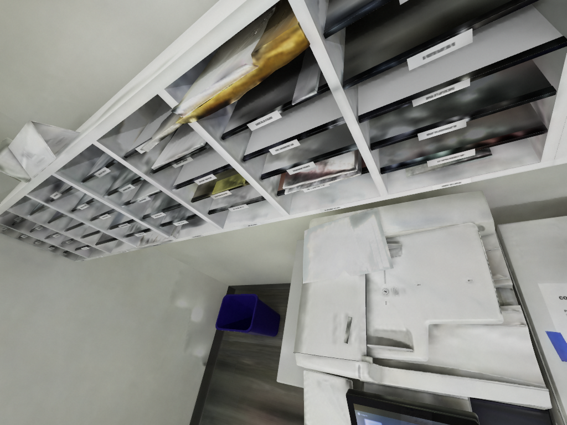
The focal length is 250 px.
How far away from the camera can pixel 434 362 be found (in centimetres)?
62.4

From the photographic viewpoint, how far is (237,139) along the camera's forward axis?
0.523m

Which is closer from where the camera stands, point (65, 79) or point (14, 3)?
point (14, 3)

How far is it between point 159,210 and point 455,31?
2.588ft

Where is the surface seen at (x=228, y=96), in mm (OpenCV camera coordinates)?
(-83, -177, 377)

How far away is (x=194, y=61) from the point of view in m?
0.348

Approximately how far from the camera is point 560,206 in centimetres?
89.4

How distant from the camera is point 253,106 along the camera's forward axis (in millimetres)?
480

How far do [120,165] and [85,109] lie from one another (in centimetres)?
28.0

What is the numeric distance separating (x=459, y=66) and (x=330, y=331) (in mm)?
635

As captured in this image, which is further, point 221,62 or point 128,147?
point 128,147

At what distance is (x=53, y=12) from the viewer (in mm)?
622

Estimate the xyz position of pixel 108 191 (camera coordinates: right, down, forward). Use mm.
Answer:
(-515, -61, 732)

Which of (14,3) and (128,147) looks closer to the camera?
(128,147)

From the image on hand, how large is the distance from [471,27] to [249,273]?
2008 millimetres

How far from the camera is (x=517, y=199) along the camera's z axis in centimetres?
89.8

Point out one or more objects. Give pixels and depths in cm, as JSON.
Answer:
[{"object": "white paper", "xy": [352, 250], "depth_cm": 77.3}, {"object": "waste bin", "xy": [258, 316], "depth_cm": 184.4}, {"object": "white office machine", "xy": [446, 313], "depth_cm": 58.0}]

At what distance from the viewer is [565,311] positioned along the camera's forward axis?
22.36 inches
